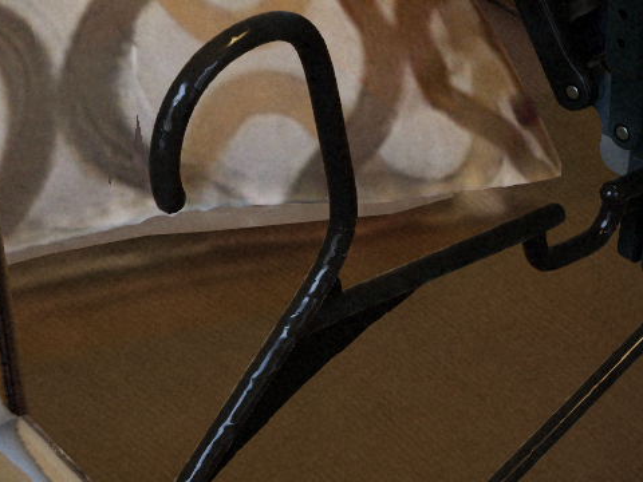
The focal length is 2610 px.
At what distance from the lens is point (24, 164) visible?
1204 mm

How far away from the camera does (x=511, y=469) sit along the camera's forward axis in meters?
0.758

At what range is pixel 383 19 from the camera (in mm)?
1255

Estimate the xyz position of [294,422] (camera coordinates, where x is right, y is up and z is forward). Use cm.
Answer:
(-1.3, -8.4, 121.3)

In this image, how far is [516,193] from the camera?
1361mm

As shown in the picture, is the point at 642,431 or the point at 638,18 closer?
the point at 638,18

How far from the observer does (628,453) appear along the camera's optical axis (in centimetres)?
120.2

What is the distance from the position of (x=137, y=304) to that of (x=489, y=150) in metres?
0.201

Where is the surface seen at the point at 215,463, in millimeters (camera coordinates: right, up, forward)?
(-26, -54, 632)

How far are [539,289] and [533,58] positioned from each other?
0.630 feet

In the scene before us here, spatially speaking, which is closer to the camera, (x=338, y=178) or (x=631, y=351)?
(x=338, y=178)

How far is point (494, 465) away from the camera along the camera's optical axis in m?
1.190

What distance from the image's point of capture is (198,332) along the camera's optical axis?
1293 millimetres

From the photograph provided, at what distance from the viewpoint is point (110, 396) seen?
1.258m

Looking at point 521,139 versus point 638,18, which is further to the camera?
point 521,139

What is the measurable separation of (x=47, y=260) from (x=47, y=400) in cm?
12.7

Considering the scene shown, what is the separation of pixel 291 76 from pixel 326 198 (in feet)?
0.195
